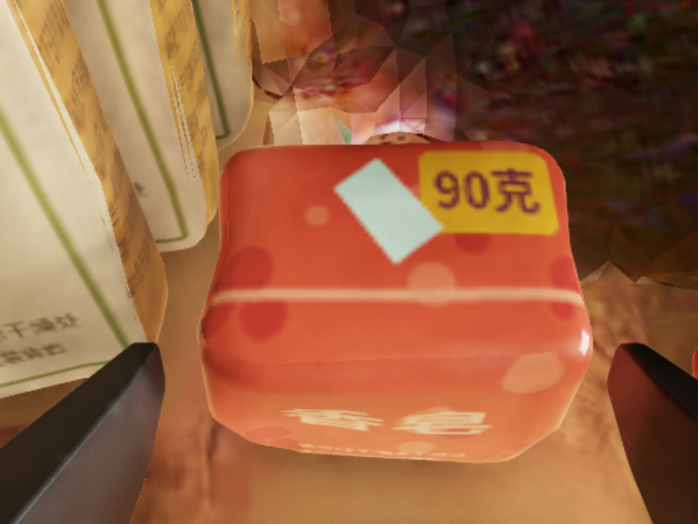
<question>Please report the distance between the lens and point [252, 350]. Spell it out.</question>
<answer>Ninety-five millimetres</answer>
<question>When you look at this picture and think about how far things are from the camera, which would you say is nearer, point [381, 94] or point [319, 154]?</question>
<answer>Point [319, 154]</answer>
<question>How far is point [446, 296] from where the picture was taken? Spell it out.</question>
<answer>Ninety-eight millimetres</answer>
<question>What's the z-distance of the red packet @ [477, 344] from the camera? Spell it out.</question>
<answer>Ninety-five millimetres</answer>
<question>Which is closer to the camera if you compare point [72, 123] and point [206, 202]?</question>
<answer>Point [72, 123]</answer>
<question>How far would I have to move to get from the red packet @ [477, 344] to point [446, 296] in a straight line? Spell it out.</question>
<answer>Nine millimetres</answer>
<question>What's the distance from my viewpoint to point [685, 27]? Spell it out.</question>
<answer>One hundred twenty-two millimetres</answer>
